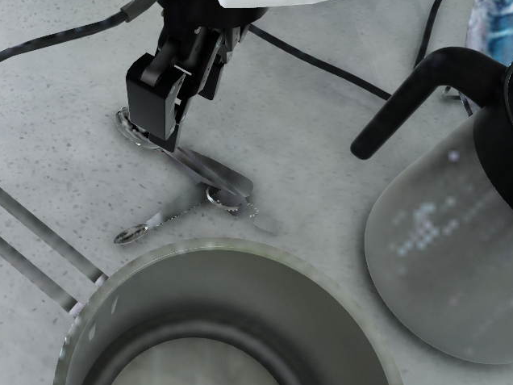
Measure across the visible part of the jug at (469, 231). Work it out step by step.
Actual size ≈ 20.4 cm
Edge pixels: (469, 48), (469, 360)
Size in the image = 360 - 48 = 312 px
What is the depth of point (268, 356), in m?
0.398
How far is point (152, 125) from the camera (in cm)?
37.0
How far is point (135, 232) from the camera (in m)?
0.440
